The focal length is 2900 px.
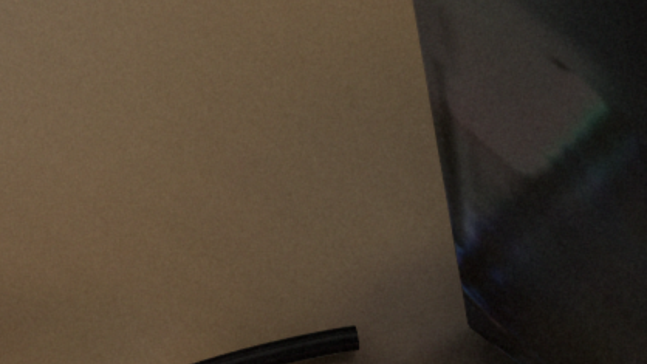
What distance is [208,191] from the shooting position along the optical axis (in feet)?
2.297

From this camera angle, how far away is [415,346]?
675 millimetres

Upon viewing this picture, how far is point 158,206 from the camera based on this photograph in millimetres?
697

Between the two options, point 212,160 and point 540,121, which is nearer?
point 540,121

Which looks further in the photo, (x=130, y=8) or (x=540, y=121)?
(x=130, y=8)

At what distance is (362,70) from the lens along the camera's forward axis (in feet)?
2.370

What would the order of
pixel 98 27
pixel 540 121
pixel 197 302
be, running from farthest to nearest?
pixel 98 27
pixel 197 302
pixel 540 121

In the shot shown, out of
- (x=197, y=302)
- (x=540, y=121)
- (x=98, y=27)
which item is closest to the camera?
(x=540, y=121)

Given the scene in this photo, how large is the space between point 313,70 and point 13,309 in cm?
10.0

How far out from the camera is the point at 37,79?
28.31 inches

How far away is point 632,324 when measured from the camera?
0.591 meters

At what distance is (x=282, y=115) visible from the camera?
71.4cm

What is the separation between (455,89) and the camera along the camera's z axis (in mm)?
560

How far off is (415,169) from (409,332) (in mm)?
47

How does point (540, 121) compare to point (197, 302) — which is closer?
point (540, 121)

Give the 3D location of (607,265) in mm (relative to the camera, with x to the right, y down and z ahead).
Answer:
(56, 17, 575)

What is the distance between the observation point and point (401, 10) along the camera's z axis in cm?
73.4

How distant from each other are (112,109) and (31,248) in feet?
0.149

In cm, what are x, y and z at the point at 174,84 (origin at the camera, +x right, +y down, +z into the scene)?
(-3.7, -2.4, 71.9)

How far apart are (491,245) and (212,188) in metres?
0.106

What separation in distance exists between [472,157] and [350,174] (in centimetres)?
12.4

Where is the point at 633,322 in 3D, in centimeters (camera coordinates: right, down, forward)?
(6.3, 2.9, 59.0)

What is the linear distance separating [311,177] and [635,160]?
190 mm
